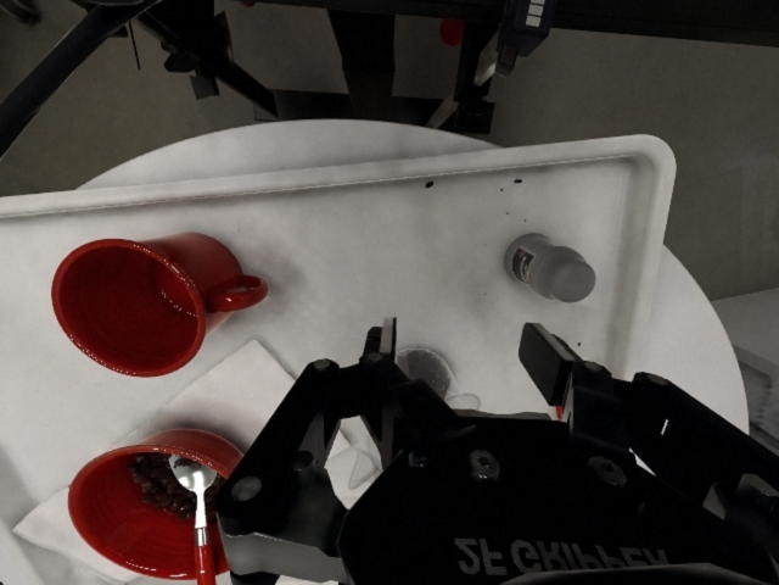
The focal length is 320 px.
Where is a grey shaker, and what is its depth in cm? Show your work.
Position in the image: (533, 266)
Endpoints: (537, 294), (561, 246)
Apparent size = sqrt((561 - 537)**2 + (294 - 246)**2) = 54 px
Real size ~ 3.6 cm
Distance from the camera = focal length * real size / apparent size = 320 * 3.6 / 54 = 21.3 cm
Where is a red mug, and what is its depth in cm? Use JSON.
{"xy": [179, 299], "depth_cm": 28.0}
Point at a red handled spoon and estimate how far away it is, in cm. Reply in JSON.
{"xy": [202, 553], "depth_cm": 30.1}
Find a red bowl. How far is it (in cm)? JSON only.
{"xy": [102, 508], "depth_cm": 30.1}
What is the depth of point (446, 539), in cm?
6.1
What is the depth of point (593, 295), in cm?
28.4
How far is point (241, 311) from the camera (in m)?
0.286
